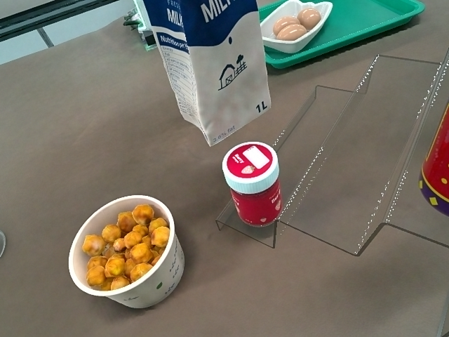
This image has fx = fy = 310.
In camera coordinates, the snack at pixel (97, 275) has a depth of 31 cm.
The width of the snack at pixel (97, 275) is 2 cm.
